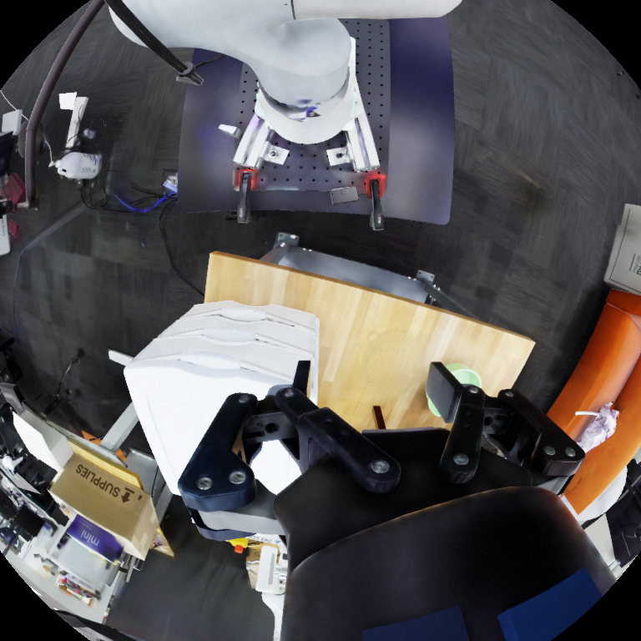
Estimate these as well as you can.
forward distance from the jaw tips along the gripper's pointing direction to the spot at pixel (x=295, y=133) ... 272 millimetres.
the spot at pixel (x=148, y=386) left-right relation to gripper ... Left.
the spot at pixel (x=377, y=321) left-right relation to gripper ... Right.
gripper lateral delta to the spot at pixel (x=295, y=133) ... 74 millimetres to the left.
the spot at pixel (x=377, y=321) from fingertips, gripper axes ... 92 millimetres to the right; 88 millimetres down; 430 millimetres forward.
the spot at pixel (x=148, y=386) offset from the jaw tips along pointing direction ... 117 millimetres.
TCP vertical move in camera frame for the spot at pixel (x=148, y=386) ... Down.
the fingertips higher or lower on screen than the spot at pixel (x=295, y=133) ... Lower.
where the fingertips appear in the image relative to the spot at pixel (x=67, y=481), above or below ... Above.
